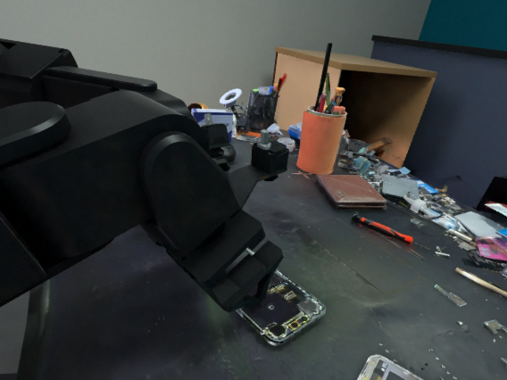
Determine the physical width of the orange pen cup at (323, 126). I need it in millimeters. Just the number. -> 82
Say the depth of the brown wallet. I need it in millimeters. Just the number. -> 588
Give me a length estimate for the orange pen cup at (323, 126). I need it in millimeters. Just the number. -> 122
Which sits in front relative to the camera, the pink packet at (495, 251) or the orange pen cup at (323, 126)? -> pink packet
